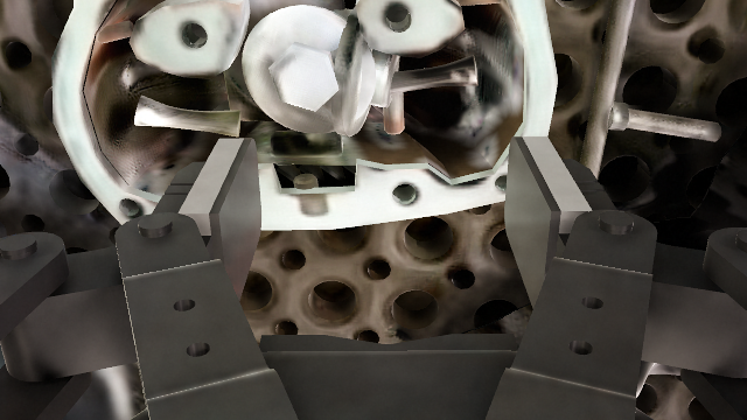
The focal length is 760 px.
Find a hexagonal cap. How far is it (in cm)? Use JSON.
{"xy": [293, 91], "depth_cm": 22.4}
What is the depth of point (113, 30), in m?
0.230
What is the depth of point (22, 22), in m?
0.268
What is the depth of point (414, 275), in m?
0.312
